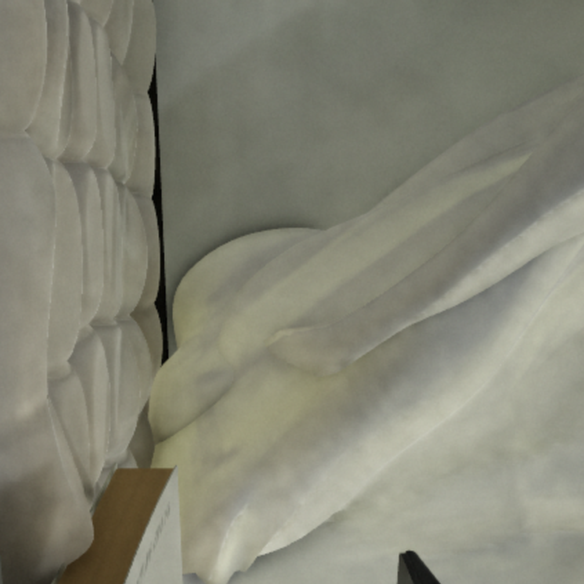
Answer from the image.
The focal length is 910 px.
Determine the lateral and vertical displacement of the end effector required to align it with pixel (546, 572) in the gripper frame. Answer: right 17.8 centimeters and down 15.5 centimeters
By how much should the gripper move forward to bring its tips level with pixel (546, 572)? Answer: about 25.9 centimeters
